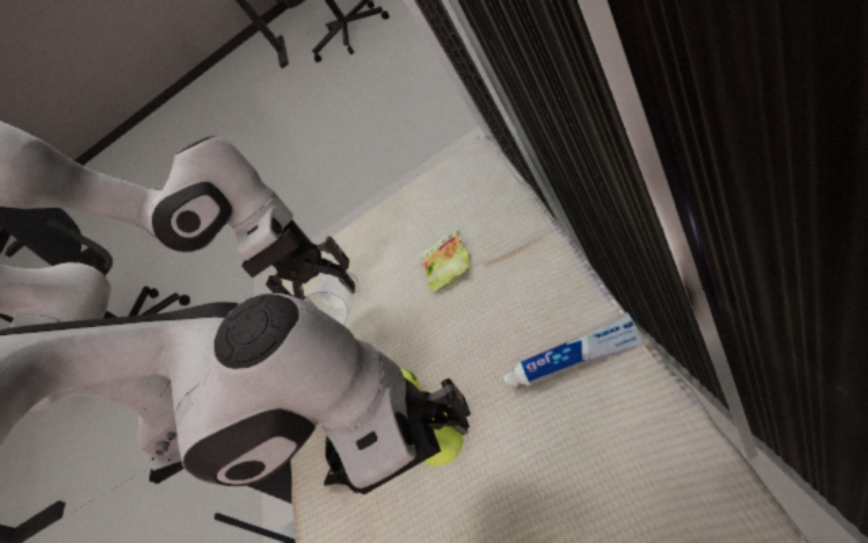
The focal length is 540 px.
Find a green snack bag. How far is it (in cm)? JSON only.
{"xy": [438, 268], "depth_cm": 99.8}
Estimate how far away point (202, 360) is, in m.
0.478
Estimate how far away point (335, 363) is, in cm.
44.4
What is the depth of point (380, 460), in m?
0.484
